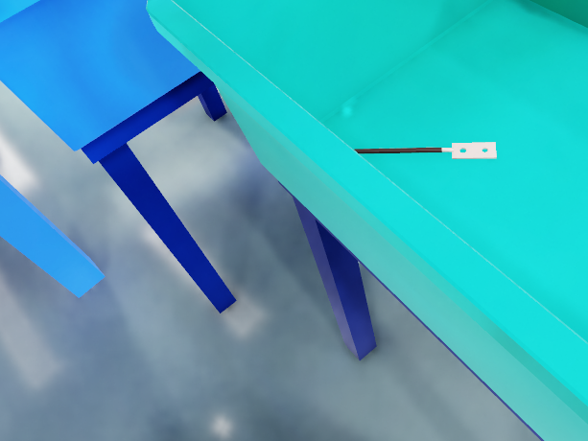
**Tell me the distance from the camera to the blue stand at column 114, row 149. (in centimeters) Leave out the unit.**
49.9

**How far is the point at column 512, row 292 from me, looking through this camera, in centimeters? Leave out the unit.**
16.8

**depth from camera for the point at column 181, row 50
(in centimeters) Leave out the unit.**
28.2

